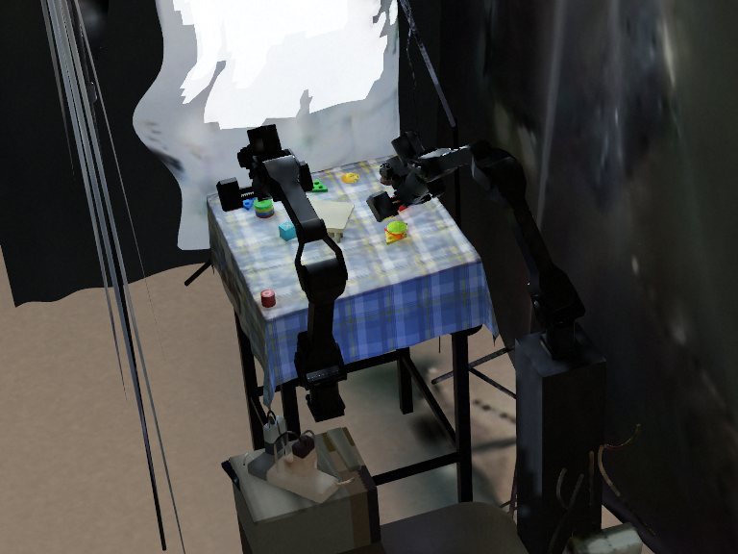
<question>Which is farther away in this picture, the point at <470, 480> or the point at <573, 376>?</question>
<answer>The point at <470, 480></answer>
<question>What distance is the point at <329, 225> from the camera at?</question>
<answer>About 3.57 m</answer>
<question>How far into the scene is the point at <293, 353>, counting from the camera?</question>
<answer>About 3.45 m</answer>
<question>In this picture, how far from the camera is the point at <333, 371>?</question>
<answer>About 3.06 m</answer>
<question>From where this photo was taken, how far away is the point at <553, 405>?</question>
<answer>About 3.22 m</answer>
